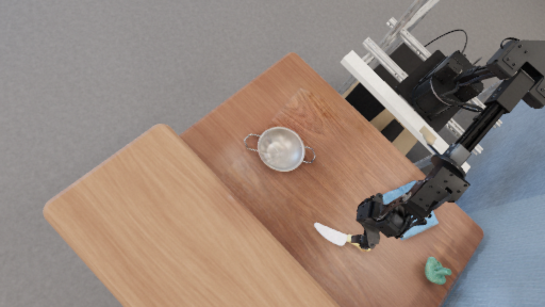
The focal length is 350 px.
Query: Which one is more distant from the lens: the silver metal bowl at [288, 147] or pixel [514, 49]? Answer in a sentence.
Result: Between the silver metal bowl at [288, 147] and pixel [514, 49], the object deeper in the scene is the silver metal bowl at [288, 147].
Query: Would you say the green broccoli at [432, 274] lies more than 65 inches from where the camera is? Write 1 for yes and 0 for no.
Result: 0
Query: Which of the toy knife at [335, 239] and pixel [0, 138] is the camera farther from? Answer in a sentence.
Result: As for the toy knife at [335, 239] and pixel [0, 138], the farther away is pixel [0, 138].
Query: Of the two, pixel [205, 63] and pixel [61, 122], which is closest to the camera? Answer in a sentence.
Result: Of pixel [205, 63] and pixel [61, 122], nearest the camera position is pixel [61, 122].
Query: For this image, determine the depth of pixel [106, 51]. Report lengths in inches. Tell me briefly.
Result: The range from the camera to pixel [106, 51] is 54.1 inches.
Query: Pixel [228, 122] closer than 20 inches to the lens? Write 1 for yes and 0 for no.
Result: 0
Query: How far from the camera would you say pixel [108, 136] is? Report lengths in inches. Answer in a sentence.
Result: The estimated depth of pixel [108, 136] from the camera is 49.7 inches.
